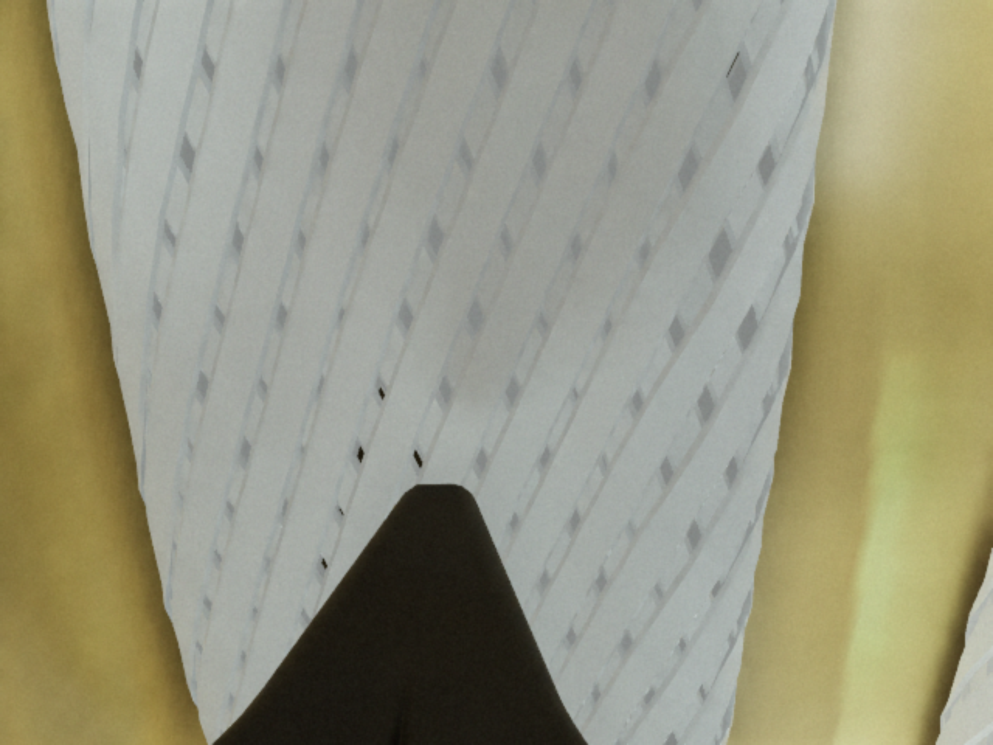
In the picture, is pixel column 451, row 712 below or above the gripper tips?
below
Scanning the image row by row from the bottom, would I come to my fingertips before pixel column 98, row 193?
yes
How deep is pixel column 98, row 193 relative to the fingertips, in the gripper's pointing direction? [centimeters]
about 2.0cm
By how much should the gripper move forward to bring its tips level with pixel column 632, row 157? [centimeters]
about 1.4cm
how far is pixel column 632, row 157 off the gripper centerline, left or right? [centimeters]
1.5cm right
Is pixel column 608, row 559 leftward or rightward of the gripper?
right
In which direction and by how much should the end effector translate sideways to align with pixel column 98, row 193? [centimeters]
2.8cm left
